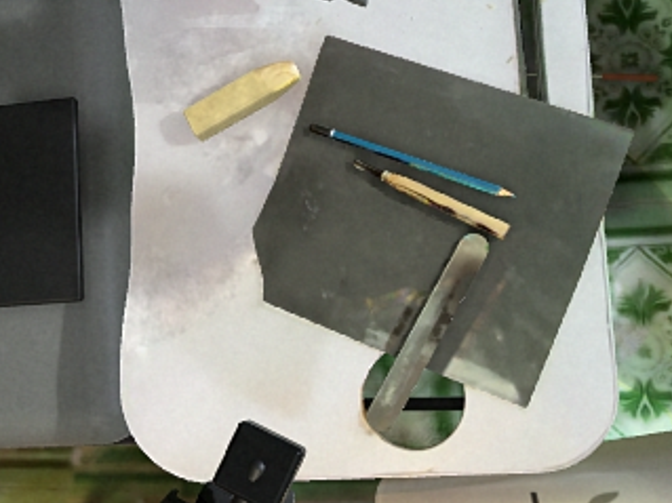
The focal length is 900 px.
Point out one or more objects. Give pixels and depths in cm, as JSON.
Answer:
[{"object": "grey flat bar", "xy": [388, 396], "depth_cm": 73.4}, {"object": "dark grey sheet", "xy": [310, 219], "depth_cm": 76.2}]

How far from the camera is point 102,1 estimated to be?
0.883m

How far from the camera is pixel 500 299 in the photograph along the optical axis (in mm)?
738

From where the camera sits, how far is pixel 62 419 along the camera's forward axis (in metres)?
0.830

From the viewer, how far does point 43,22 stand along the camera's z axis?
2.874 feet

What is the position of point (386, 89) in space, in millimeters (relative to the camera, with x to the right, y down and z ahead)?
(41, -135, 767)

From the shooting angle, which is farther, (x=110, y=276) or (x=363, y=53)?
(x=110, y=276)

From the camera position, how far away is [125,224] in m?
0.869

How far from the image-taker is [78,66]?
867 millimetres

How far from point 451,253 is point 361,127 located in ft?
0.426

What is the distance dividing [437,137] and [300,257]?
0.490 feet

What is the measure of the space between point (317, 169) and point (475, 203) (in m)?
0.133

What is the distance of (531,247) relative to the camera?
74.0 centimetres

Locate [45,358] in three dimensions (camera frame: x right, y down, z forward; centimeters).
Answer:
(-27.7, 10.2, 83.6)

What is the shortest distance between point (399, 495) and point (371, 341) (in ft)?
0.446

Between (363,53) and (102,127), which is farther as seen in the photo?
(102,127)

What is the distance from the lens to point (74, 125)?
854mm
